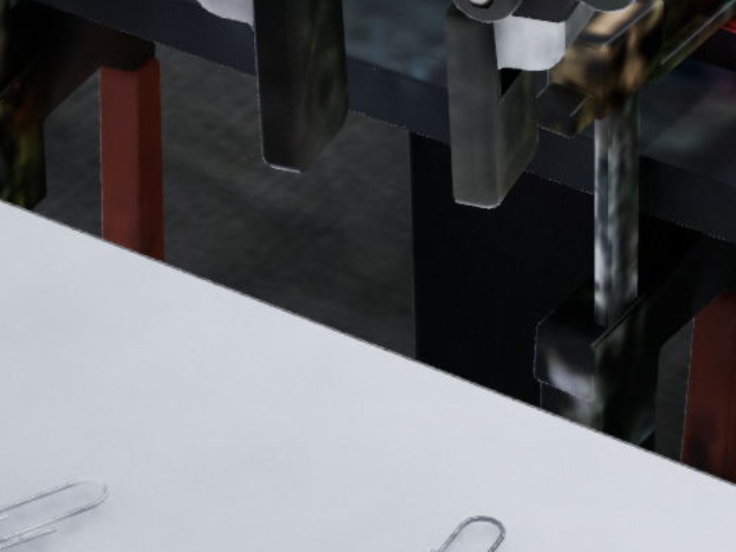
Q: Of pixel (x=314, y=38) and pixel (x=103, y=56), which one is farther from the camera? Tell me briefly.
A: Looks like pixel (x=103, y=56).
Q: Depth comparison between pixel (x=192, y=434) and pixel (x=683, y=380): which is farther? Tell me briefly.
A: Looks like pixel (x=683, y=380).
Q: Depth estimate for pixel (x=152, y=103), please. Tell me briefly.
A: Its depth is about 1084 mm.
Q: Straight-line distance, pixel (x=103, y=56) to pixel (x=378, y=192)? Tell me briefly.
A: Approximately 1212 mm.
